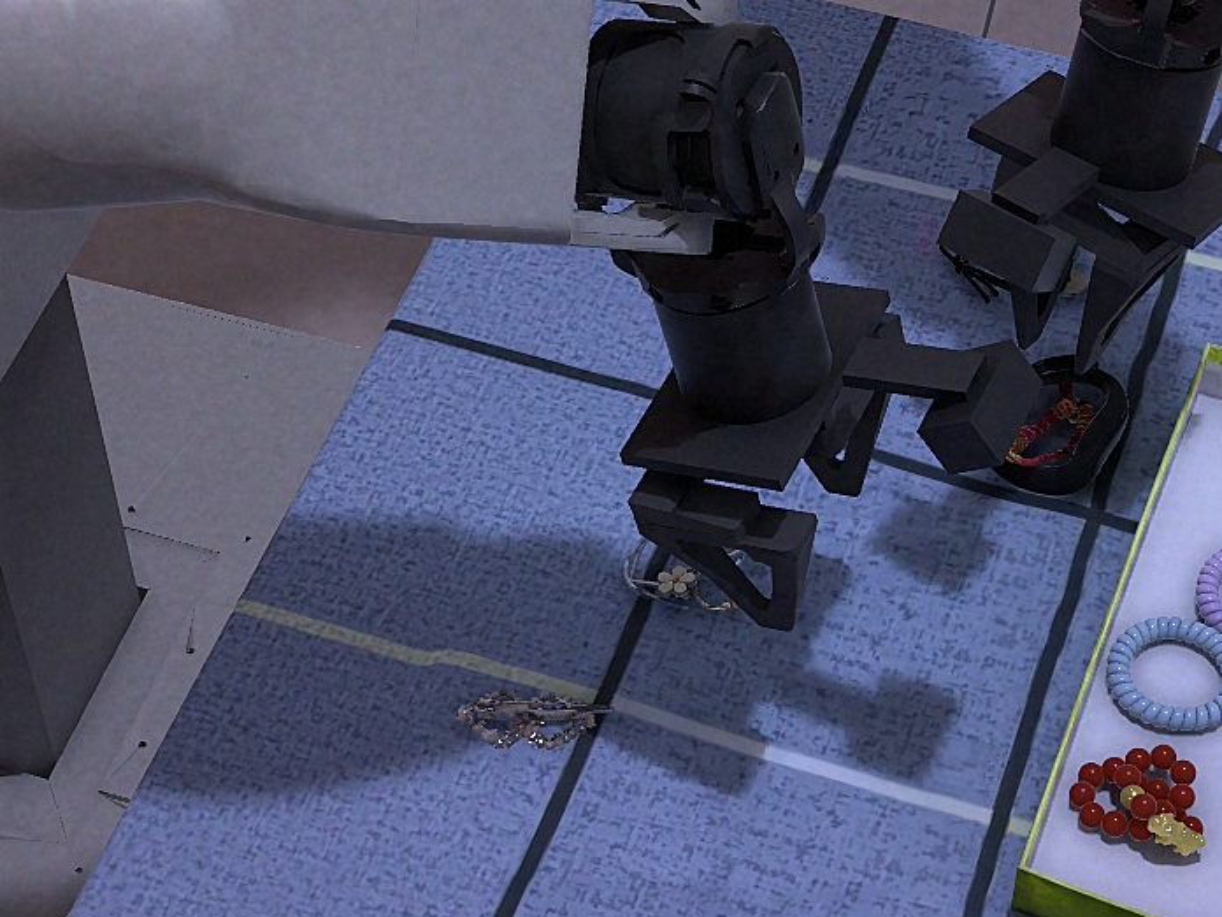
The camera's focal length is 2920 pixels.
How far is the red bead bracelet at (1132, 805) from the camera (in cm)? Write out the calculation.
Actual size ≈ 4.5 cm
Edge pixels: (1078, 812), (1195, 797)
Size in pixels = √((1195 − 1078)² + (812 − 797)²) = 118 px
Distance = focal length × actual size / size in pixels = 2920 × 4.5 / 118 = 111.4 cm
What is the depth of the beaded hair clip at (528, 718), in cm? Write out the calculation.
Actual size ≈ 5.6 cm
Edge pixels: (454, 716), (595, 721)
Size in pixels = √((595 − 454)² + (721 − 716)²) = 141 px
Distance = focal length × actual size / size in pixels = 2920 × 5.6 / 141 = 116.0 cm
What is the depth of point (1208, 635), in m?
1.185
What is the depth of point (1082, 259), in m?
1.328
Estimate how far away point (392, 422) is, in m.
1.263
